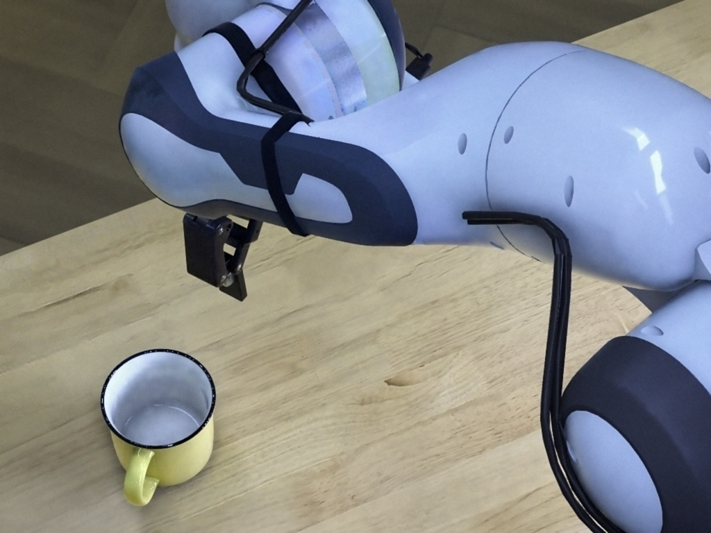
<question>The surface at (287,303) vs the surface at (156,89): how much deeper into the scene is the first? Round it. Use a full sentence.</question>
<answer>The surface at (287,303) sits deeper in the scene than the surface at (156,89), by 0.7 m.</answer>
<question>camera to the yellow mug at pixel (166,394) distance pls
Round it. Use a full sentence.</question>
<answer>The depth at the yellow mug at pixel (166,394) is 1.7 m.</answer>
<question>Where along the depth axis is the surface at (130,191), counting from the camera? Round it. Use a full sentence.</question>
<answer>Along the camera's viewing axis, the surface at (130,191) is 2.7 m out.</answer>
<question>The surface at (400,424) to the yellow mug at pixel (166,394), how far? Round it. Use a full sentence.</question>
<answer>A straight line from the surface at (400,424) to the yellow mug at pixel (166,394) would be 0.2 m long.</answer>
